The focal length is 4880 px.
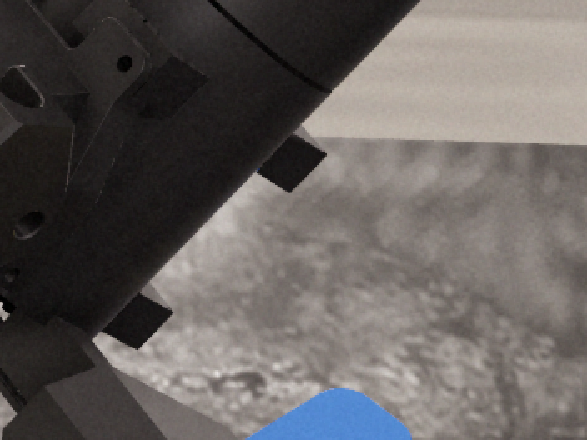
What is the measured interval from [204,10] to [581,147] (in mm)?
576

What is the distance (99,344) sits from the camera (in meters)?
1.343

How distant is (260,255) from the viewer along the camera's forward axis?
1.377 m

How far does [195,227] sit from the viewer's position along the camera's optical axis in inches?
34.82

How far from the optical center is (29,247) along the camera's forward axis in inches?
32.73

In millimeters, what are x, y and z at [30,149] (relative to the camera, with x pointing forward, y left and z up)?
(813, 44, 12)

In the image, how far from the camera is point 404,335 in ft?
4.456

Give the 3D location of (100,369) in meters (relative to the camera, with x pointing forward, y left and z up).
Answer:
(0.845, 0.033, -0.026)

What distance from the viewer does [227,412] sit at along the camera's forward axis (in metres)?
1.329

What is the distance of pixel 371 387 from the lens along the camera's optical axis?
1342mm

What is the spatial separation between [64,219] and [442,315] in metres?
0.518

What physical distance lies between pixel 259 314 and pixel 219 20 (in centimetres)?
50.5

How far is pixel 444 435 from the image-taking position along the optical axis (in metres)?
1.331

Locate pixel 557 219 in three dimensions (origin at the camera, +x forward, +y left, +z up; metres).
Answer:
(1.401, -0.076, 0.000)

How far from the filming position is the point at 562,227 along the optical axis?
139.8cm
